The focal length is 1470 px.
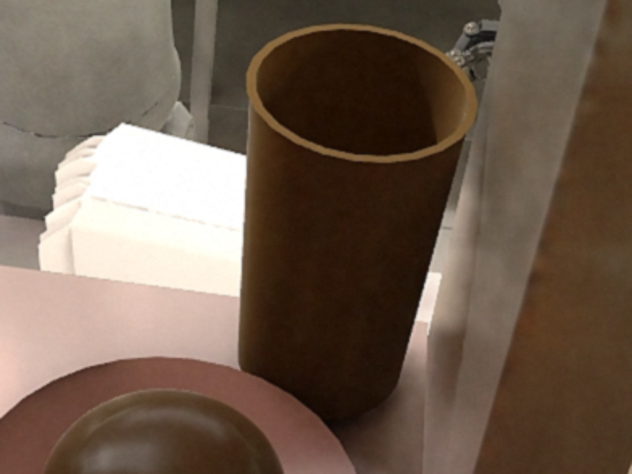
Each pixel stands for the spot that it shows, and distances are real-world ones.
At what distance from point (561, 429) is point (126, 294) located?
308 mm

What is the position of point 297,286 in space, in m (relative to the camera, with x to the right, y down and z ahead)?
(-0.008, 0.021, 0.628)

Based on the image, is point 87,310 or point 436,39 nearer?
point 87,310

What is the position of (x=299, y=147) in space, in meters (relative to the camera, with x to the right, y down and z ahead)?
(-0.007, -0.035, 0.579)

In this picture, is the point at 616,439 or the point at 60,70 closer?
the point at 616,439

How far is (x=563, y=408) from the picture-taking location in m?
0.479

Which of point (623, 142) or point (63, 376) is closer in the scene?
point (623, 142)

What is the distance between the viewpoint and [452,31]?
3.020m

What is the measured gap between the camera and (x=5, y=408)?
671mm

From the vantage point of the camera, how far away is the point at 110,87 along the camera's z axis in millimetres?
1499

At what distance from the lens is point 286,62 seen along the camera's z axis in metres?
0.636

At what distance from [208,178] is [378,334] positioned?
0.531 metres

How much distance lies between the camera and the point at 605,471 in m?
0.498

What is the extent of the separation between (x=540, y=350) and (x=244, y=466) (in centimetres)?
17.6

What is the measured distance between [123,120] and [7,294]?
82.6 cm

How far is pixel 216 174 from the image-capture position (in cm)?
116.1

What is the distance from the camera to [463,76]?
0.623m

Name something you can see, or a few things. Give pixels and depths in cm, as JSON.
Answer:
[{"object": "tall brown container", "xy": [339, 208], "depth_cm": 59.2}]
